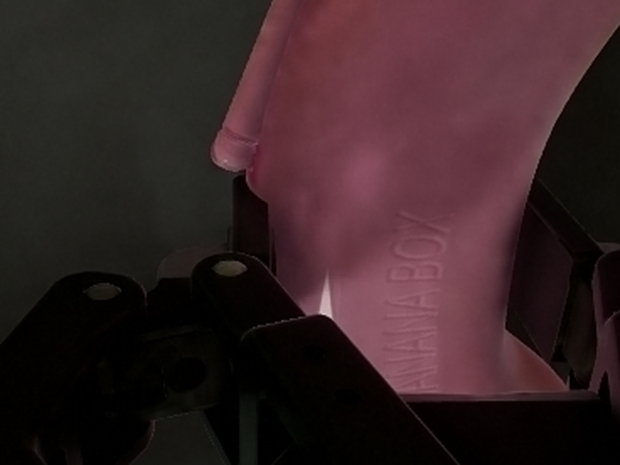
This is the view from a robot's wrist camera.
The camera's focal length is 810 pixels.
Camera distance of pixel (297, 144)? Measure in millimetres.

The camera is 140 mm from pixel (297, 144).

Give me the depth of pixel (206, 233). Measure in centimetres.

It's about 22.4 cm away.

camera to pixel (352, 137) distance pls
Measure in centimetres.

It's 13.5 cm away.

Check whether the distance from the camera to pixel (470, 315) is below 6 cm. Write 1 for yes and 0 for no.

0

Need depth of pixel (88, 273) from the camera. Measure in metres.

0.117 m.

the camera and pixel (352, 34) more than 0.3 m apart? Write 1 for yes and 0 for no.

0

